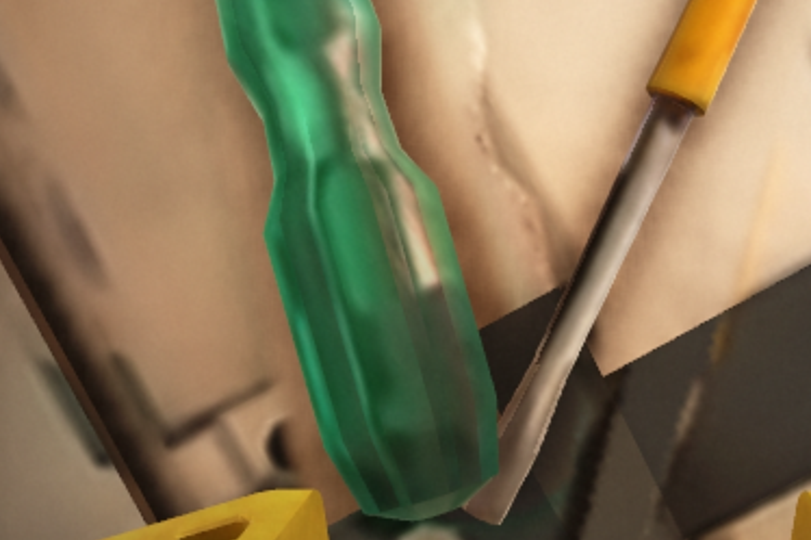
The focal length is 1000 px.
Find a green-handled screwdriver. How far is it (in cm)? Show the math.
Position in the image: (408, 324)
Endpoints: (269, 254), (441, 204)
Size in pixels = √((441 − 269)² + (254 − 204)²) = 179 px
Actual size ≈ 2.5 cm
Depth = focal length × actual size / size in pixels = 1000 × 2.5 / 179 = 14.0 cm
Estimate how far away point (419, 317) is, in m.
0.14
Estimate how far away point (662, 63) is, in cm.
15.0
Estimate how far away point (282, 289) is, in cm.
13.8
